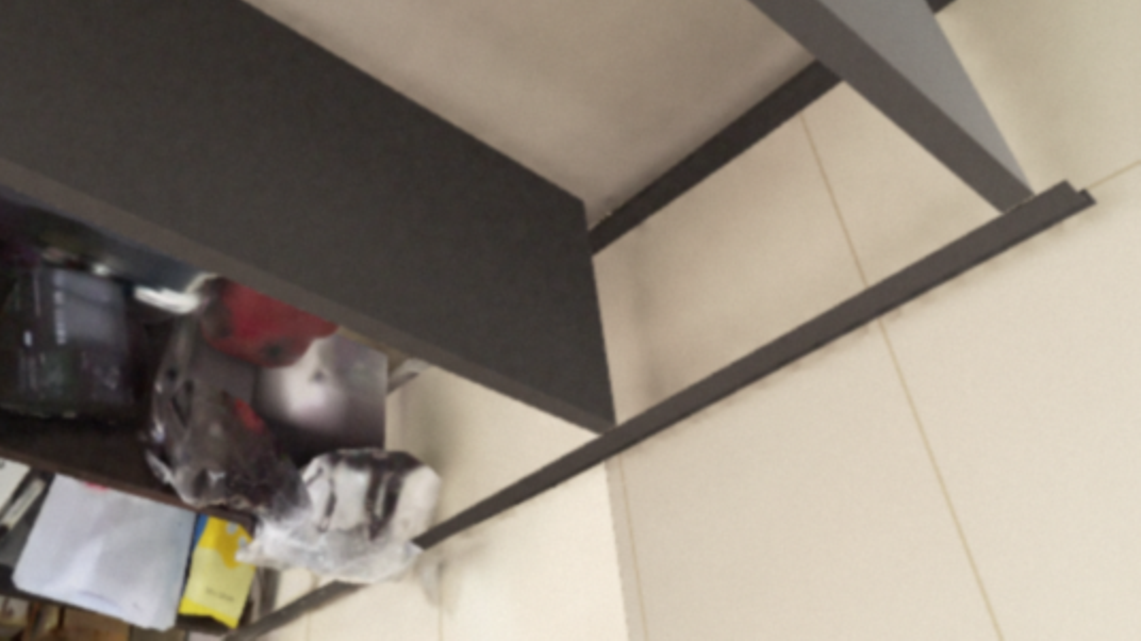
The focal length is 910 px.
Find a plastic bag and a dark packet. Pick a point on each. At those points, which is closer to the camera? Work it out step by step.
Plastic bag: at (379, 520), depth ≈ 109.4 cm
Dark packet: at (32, 354), depth ≈ 95.9 cm
Depths: 95.9 < 109.4
Answer: dark packet
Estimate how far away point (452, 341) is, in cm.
79.6
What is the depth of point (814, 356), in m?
0.84
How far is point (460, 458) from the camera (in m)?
1.20
